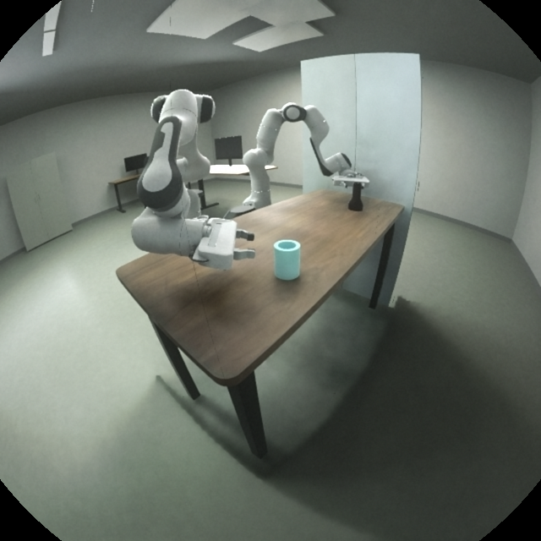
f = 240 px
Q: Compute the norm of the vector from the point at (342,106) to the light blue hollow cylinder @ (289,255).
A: 49.0 inches
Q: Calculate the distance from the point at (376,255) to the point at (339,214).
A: 25.1 inches
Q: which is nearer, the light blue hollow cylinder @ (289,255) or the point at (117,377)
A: the light blue hollow cylinder @ (289,255)
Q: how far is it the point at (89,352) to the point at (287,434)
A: 54.4 inches
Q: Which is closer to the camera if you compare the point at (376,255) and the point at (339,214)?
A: the point at (339,214)
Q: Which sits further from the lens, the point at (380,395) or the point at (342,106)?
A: the point at (342,106)
